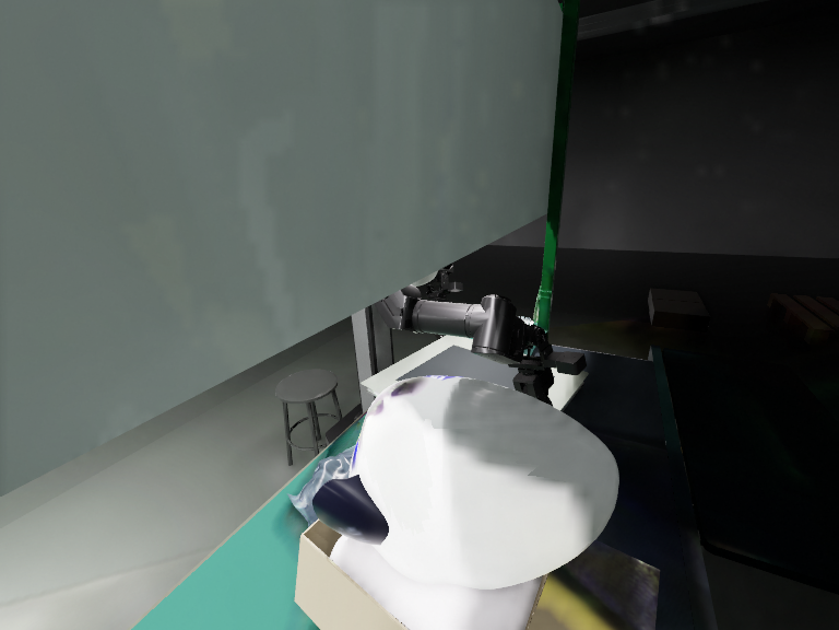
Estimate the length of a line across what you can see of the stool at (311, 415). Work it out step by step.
Physical size ≈ 27.1 cm
Endpoints: (284, 420), (340, 410)
Size in pixels = sqrt((340 - 284)^2 + (420 - 410)^2) = 57 px
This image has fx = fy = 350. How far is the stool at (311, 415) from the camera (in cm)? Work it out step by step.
Depth = focal length * physical size / size in pixels = 350 * 27.1 / 57 = 166.4 cm
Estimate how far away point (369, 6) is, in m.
0.344
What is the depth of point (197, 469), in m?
1.813
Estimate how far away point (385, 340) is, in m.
1.433
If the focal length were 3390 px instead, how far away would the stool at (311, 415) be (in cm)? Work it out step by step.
Depth = focal length * physical size / size in pixels = 3390 * 27.1 / 57 = 1611.7 cm
